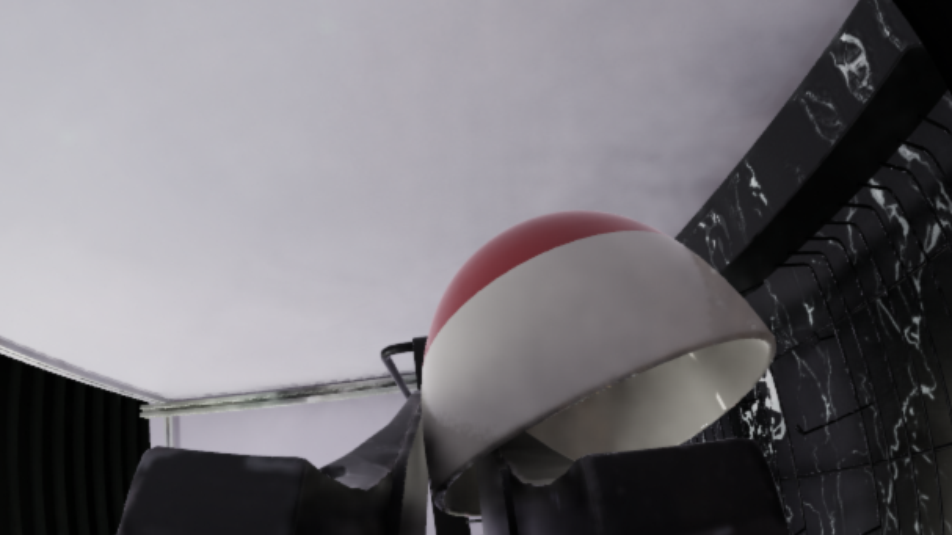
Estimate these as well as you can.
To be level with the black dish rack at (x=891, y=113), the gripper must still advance 0.033 m.
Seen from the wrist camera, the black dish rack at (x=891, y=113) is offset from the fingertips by 0.169 m right.
